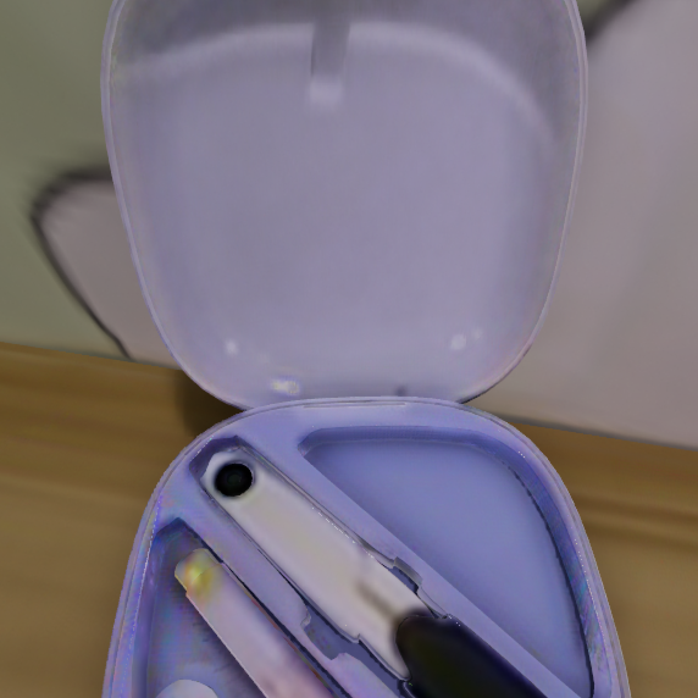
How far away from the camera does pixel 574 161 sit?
0.404 feet

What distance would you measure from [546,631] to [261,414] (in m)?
0.10

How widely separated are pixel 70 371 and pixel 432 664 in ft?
0.63

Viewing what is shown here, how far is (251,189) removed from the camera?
0.446 feet

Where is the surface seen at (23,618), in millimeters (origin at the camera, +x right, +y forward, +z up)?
(-106, 132, -89)

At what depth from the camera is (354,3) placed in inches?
4.91

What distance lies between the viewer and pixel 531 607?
103mm

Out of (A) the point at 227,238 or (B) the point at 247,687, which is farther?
(A) the point at 227,238

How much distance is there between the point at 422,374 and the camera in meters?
0.15

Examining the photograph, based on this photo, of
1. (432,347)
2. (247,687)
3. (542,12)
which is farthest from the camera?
(432,347)

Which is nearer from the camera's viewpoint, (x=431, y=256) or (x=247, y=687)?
(x=247, y=687)

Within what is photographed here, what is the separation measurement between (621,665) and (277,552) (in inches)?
3.30

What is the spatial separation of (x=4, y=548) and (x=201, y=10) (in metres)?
0.17

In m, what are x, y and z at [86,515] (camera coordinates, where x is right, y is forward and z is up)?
(-0.096, 0.156, -0.063)

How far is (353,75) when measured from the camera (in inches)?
5.08

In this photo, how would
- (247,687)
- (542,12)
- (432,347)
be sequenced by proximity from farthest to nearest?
(432,347) > (542,12) > (247,687)

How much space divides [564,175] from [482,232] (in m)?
0.02

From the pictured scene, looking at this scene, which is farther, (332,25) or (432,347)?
(432,347)

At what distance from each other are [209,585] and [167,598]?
0.060ft

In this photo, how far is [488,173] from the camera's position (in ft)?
0.44

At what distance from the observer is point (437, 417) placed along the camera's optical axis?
13.3 cm

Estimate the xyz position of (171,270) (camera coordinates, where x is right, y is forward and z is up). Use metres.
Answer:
(-0.051, 0.137, 0.020)

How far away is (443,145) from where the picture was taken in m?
0.13
